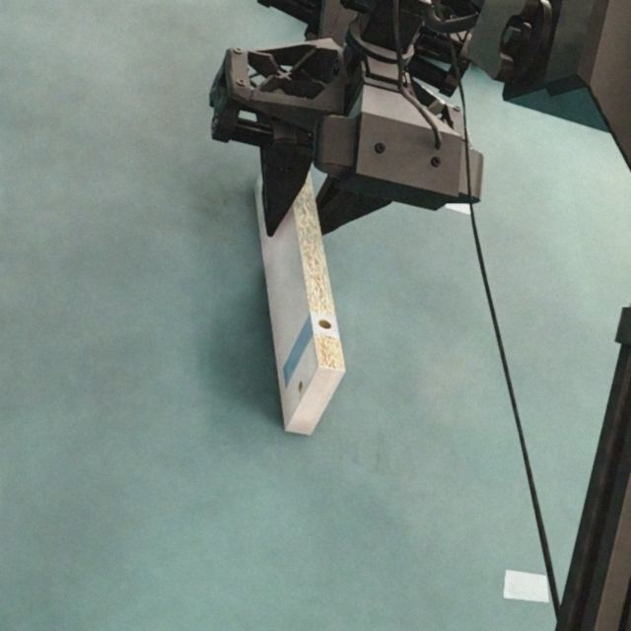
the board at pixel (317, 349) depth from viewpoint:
68.9 centimeters
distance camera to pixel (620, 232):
100.4 centimeters
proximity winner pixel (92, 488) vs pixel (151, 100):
pixel (92, 488)
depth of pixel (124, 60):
92.4 centimeters
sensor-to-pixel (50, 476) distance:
63.2 centimeters
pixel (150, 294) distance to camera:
75.4 centimeters
